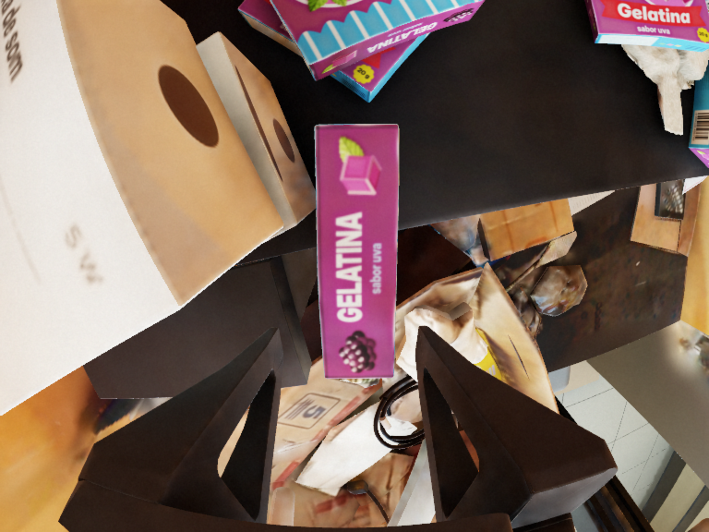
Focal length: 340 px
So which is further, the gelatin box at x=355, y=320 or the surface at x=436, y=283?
Farther: the surface at x=436, y=283

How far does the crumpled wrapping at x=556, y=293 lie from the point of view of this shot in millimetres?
That's 554 mm.

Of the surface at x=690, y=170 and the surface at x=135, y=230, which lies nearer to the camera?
Pretty sure it's the surface at x=135, y=230.

